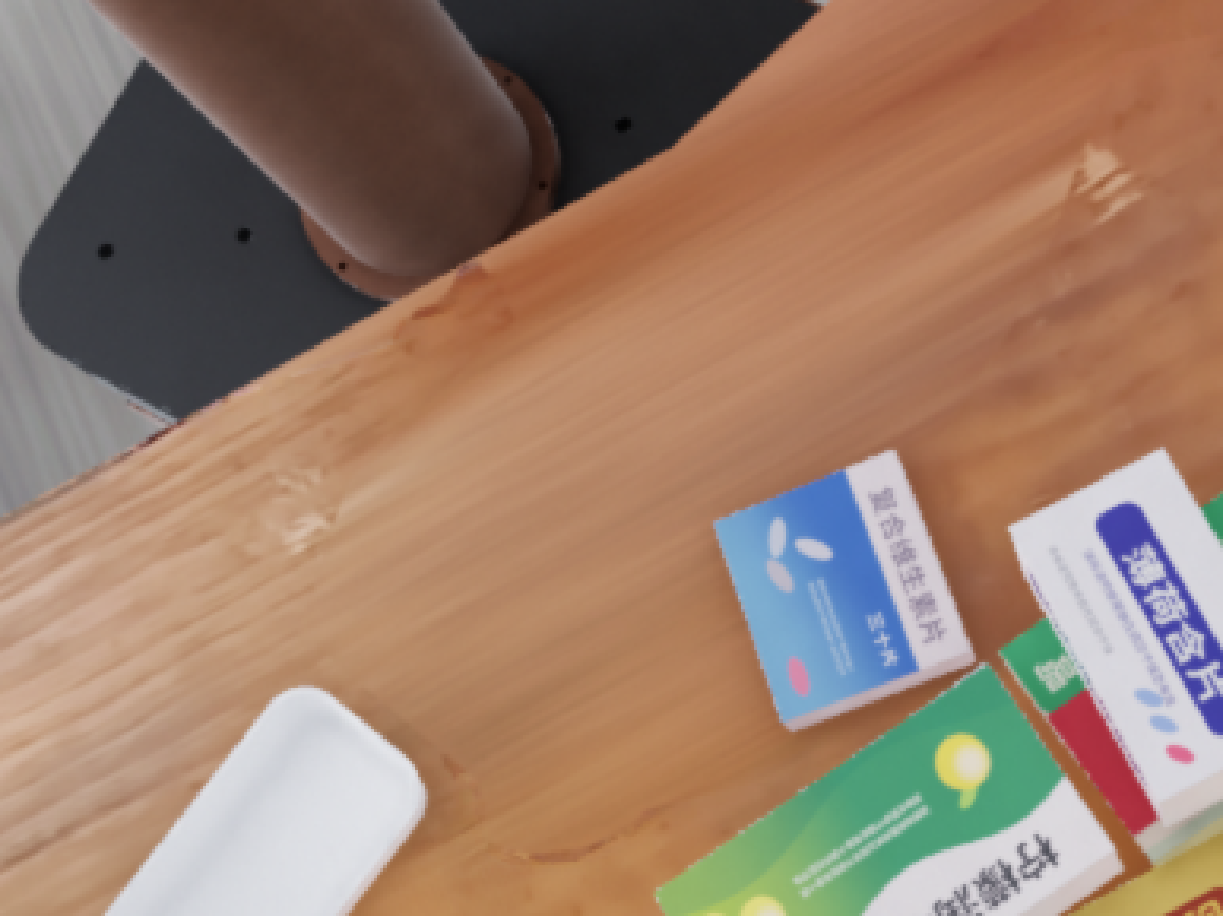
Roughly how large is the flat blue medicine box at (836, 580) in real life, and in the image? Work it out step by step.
Actual span ~ 9.0 cm
Edge pixels: (801, 487), (881, 696)
Apparent span = sqrt((881 - 801)**2 + (696 - 487)**2) = 224 px
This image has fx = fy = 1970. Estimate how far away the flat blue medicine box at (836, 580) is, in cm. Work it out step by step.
Depth = focal length * actual span / apparent span = 1970 * 9.0 / 224 = 79.2 cm
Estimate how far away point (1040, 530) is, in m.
0.667
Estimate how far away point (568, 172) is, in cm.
139.3
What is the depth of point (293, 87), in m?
1.126
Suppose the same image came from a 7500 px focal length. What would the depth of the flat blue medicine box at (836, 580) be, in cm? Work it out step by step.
Depth = focal length * actual span / apparent span = 7500 * 9.0 / 224 = 301.3 cm
